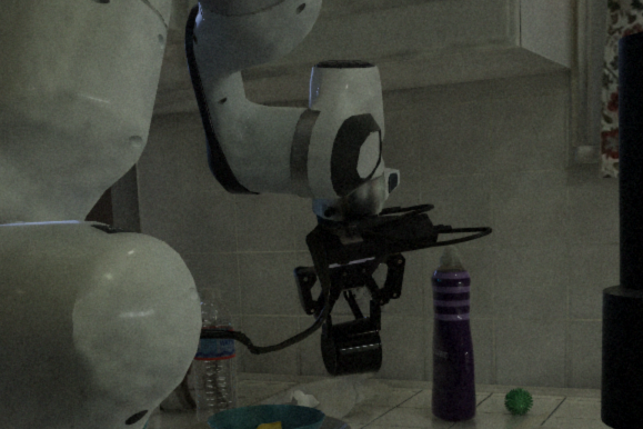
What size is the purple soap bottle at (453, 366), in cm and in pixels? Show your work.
Actual size ≈ 21.3 cm
Edge pixels: (453, 265), (453, 422)
Size in the image = 422 − 265 = 157 px
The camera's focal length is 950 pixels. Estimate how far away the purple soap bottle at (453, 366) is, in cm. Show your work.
Depth = focal length × actual size ÷ size in the image = 950 × 21.3 ÷ 157 = 128.9 cm
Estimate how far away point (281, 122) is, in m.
1.01
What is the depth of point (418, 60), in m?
1.18
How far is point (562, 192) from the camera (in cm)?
139.7
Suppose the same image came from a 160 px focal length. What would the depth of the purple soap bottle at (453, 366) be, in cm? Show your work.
Depth = focal length × actual size ÷ size in the image = 160 × 21.3 ÷ 157 = 21.7 cm
